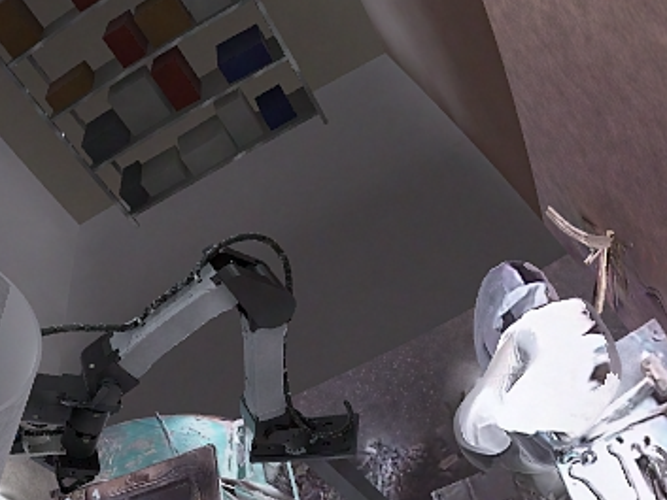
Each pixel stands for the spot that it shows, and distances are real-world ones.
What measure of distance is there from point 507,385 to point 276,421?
0.66 metres

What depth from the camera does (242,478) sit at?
106.6 centimetres

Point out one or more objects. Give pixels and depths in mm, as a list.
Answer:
- crumpled white sheet (560, 348): 1250 mm

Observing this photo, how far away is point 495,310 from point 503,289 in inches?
2.68

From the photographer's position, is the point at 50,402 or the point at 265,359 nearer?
the point at 50,402

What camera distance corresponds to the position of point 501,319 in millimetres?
1649

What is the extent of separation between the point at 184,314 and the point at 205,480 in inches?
11.45

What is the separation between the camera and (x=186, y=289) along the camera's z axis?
0.75 metres

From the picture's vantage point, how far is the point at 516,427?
1246mm

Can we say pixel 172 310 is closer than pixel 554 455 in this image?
Yes

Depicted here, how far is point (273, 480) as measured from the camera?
111.2cm

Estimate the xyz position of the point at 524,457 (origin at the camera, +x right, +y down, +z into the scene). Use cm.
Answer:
(49.6, 52.9, 136.6)

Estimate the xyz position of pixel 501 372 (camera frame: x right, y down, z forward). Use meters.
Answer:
(0.444, 0.322, 1.456)

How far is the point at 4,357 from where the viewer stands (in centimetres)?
50.3

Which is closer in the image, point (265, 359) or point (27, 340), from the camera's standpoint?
point (27, 340)

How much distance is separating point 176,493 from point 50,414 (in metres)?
0.27

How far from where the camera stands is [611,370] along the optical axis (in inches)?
45.54

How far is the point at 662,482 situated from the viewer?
1.01m
